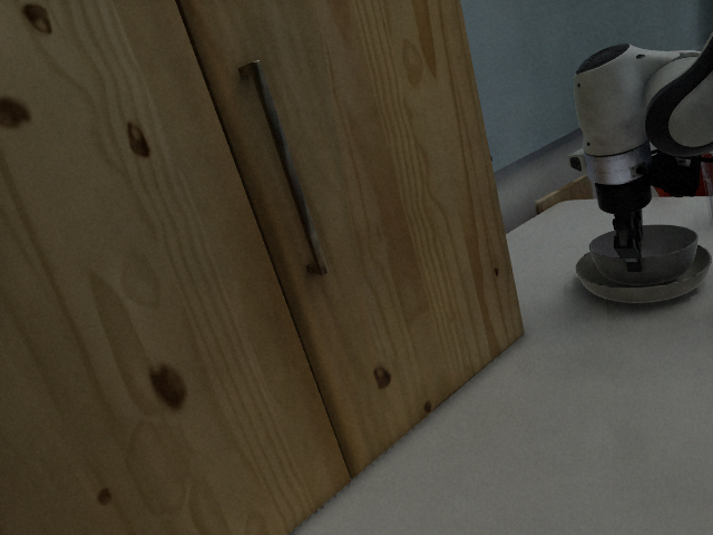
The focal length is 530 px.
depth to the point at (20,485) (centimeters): 46
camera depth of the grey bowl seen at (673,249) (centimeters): 96
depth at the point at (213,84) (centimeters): 53
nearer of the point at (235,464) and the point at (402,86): point at (235,464)
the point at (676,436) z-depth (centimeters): 62
